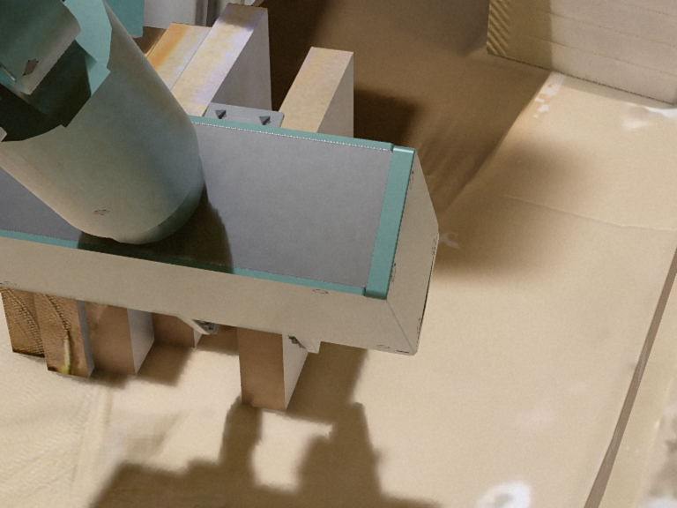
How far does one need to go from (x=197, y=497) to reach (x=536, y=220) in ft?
0.77

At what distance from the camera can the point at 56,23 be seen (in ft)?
0.87

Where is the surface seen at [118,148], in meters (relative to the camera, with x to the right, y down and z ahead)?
(-0.051, -0.024, 0.327)

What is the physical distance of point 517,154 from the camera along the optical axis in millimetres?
740

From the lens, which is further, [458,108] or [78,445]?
[458,108]

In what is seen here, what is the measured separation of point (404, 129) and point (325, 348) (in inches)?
6.92

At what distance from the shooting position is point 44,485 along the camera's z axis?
0.57m

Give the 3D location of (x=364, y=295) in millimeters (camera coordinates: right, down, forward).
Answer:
(7, 11, 384)

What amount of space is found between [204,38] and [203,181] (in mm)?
246

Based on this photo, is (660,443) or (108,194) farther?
(660,443)

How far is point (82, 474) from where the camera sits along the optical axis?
57.0cm

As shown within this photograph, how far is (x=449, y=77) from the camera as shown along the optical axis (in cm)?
79.9

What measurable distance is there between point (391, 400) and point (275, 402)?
0.163 feet

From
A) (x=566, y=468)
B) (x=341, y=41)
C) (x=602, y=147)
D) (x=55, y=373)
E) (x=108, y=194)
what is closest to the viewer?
(x=108, y=194)

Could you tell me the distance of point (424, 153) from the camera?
0.74m

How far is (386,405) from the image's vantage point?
1.968 ft

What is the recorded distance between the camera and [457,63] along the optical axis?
2.658ft
